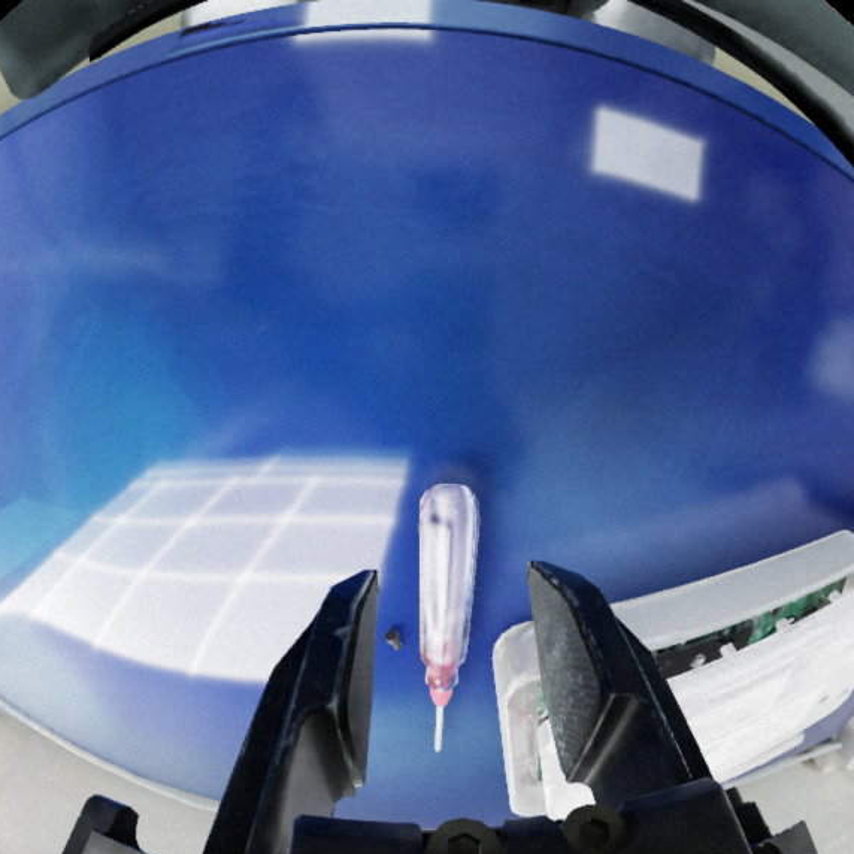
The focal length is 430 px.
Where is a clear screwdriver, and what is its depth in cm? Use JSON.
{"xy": [442, 633], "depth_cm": 12.6}
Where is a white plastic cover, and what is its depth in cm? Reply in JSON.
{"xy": [766, 678], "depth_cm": 9.2}
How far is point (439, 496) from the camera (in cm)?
11.4
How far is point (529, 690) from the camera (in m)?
0.155
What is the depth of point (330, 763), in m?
0.056
